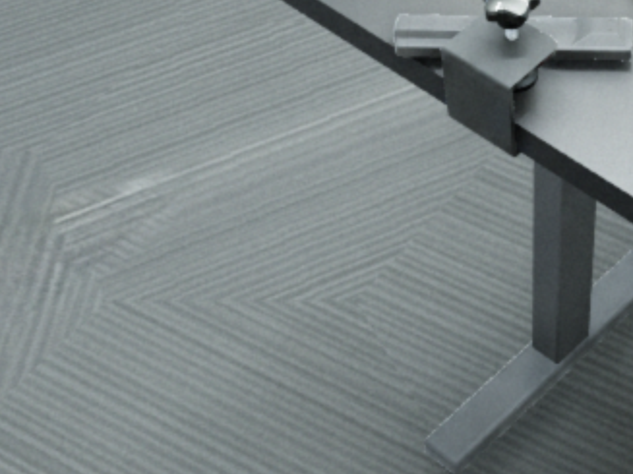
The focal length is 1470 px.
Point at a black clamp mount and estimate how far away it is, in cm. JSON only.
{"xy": [479, 53], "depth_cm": 121.1}
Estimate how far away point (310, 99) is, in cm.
246.4
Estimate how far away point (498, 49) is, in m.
1.212
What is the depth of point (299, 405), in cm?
209.8
